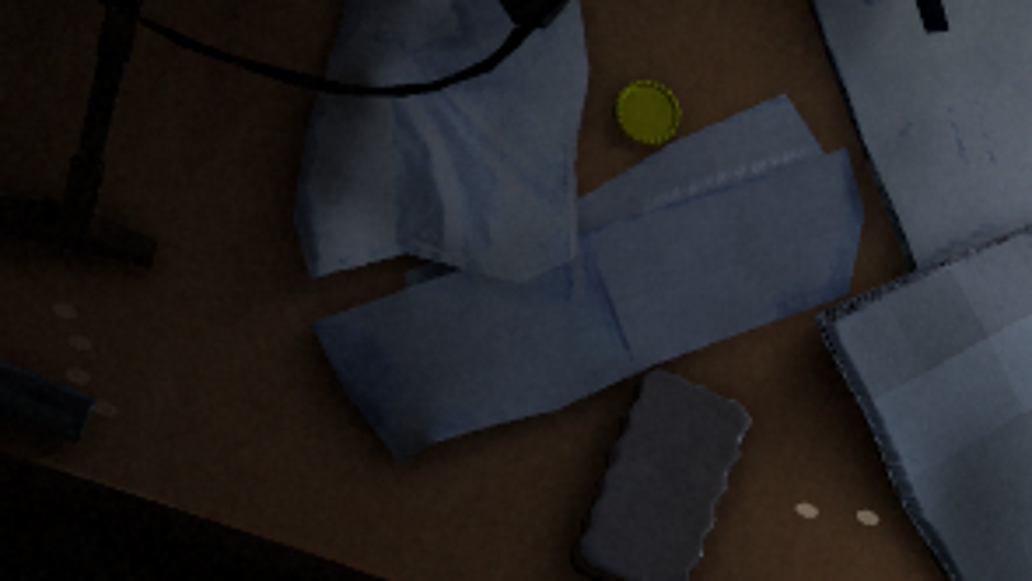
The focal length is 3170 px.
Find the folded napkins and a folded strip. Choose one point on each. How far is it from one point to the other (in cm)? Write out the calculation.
Folded napkins: pixel (974, 418), depth ~ 155.9 cm
Folded strip: pixel (484, 327), depth ~ 149.5 cm
Offset across the image ~ 23.7 cm
Depth offset = 155.9 - 149.5 = 6.4 cm
Straight-line distance = sqrt(offset across the image**2 + depth offset**2) = sqrt(23.7**2 + 6.4**2) = 24.5 cm
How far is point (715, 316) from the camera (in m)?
1.55
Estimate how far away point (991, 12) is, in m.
1.64
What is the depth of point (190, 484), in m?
1.44
